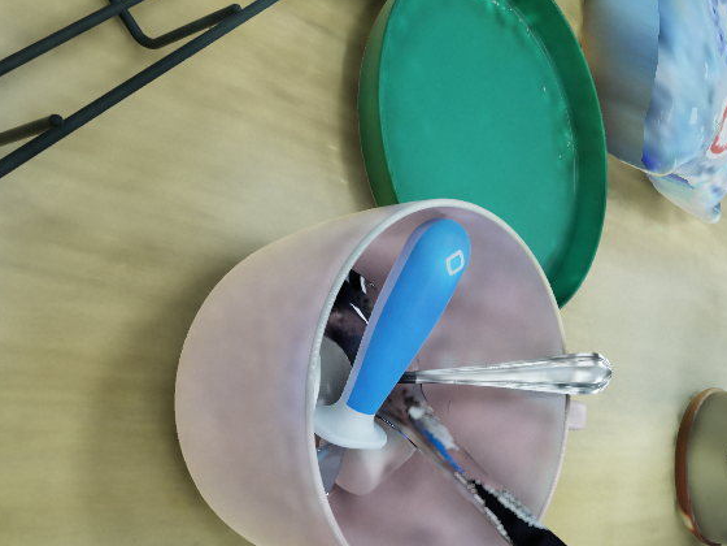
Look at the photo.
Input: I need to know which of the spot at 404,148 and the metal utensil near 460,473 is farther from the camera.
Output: the spot at 404,148
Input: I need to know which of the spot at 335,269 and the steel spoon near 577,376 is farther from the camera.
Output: the steel spoon near 577,376
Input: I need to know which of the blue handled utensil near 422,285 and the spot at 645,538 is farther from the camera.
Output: the spot at 645,538
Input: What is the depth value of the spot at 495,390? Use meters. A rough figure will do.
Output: 0.31 m
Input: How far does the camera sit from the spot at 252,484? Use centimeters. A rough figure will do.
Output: 22 cm
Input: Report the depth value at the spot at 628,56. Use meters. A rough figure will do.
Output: 0.45 m
